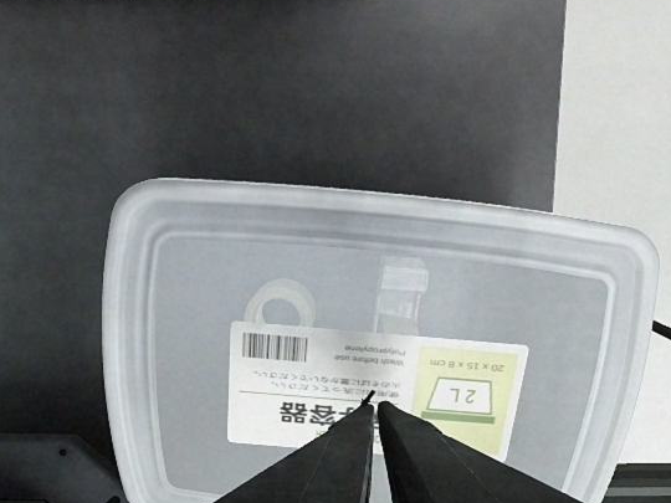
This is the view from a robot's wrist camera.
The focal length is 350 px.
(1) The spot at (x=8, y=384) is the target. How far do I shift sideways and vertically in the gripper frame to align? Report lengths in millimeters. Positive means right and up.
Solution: [-237, -48]
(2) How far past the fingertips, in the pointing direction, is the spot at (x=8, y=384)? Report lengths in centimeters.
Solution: 10.4
